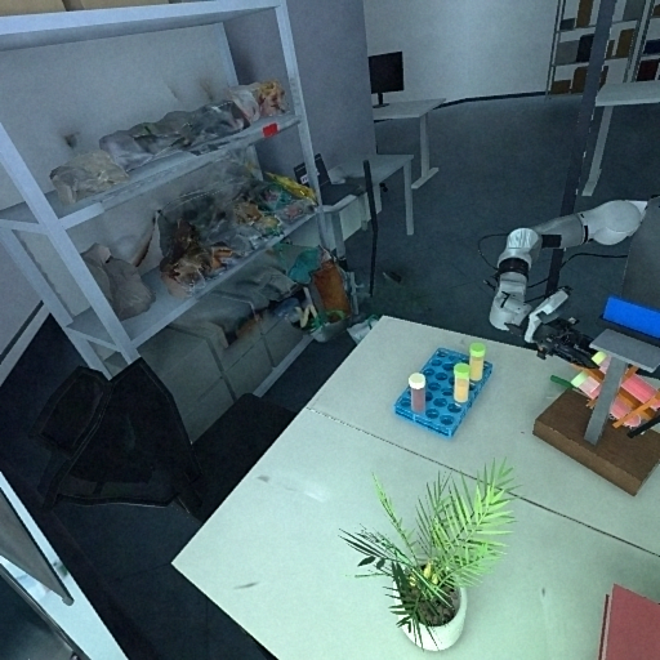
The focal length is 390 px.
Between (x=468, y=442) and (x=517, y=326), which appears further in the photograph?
(x=468, y=442)

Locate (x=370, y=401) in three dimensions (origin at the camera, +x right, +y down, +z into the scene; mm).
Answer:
(95, 167, 924)

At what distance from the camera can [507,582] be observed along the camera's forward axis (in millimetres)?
594

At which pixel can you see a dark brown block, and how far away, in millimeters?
(583, 420), 738 millimeters

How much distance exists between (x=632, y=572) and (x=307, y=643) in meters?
0.486

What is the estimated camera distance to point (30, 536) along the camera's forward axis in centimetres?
80.2

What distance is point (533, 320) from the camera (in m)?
0.693

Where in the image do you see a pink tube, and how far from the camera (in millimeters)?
(649, 392), 611 millimeters

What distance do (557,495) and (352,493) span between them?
0.358m

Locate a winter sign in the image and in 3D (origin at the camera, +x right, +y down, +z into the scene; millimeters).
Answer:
(625,316), at (451, -21, 603)

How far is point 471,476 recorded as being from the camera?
29.01 inches

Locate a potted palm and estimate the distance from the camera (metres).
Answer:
(427,585), 0.406 metres

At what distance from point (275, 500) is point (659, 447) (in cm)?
68.5

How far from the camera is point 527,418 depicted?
81.7 centimetres

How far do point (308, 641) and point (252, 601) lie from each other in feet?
0.361

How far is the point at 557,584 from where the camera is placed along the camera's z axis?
582 mm

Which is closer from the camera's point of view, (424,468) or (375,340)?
(424,468)

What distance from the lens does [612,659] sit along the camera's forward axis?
0.433 metres

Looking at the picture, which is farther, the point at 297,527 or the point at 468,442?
the point at 468,442

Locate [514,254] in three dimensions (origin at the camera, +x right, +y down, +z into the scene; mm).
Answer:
(383, -156, 818)

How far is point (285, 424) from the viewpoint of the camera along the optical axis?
52.86 inches
